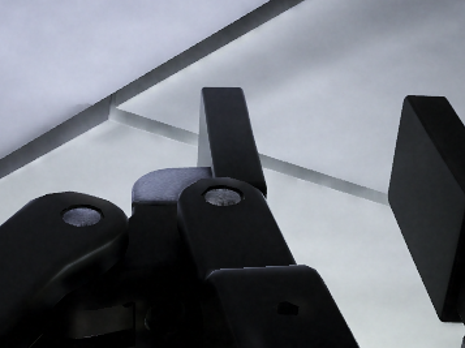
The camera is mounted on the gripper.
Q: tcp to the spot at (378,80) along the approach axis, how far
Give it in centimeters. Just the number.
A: 7.5
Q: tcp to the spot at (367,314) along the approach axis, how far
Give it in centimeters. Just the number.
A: 26.1
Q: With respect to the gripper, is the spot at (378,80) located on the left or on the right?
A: right
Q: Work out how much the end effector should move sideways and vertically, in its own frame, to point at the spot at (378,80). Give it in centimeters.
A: 2.9 to the right / 2.1 down
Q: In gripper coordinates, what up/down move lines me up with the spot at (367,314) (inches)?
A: 9.2 down
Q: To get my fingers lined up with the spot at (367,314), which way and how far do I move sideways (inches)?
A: 3.4 to the right
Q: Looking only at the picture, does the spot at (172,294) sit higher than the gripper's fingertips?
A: no
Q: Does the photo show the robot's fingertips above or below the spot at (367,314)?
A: above
